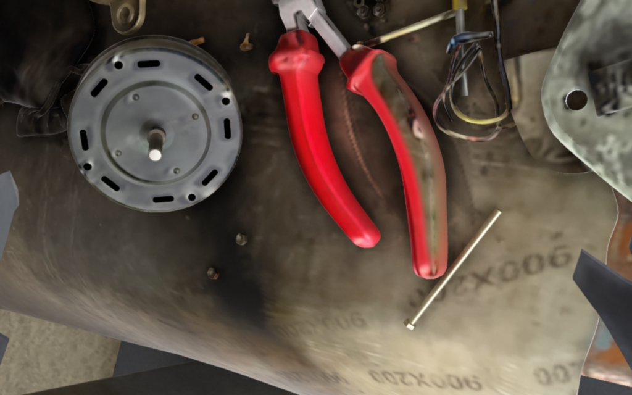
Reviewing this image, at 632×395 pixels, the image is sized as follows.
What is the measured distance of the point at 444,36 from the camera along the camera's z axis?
1.204ft

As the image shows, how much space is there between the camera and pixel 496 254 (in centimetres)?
34.7

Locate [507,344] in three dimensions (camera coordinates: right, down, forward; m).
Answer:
(0.089, 0.068, 0.343)

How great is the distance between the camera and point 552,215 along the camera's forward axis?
33.5 centimetres

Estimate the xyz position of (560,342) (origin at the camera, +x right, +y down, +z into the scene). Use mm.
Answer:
(109, 65, 330)

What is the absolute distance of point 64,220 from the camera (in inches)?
19.89

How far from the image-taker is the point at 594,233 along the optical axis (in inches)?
12.78

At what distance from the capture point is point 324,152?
383mm

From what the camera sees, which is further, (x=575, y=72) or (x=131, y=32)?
(x=131, y=32)

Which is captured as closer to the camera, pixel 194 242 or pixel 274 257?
pixel 274 257

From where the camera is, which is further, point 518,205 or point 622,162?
point 518,205

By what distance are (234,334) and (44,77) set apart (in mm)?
216

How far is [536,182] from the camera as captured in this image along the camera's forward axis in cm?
33.9

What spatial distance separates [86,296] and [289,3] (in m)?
0.267

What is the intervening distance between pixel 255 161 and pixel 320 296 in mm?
87

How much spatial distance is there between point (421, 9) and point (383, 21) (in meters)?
0.022

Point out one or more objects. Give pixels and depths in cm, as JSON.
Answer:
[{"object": "coloured wires", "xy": [466, 35], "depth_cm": 33.5}, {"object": "grey fan motor", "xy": [159, 142], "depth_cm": 37.0}, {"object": "long bolt", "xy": [411, 323], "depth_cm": 36.2}, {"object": "red handled pliers", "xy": [397, 103], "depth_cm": 35.3}]

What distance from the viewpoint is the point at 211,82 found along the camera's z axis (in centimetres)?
38.8
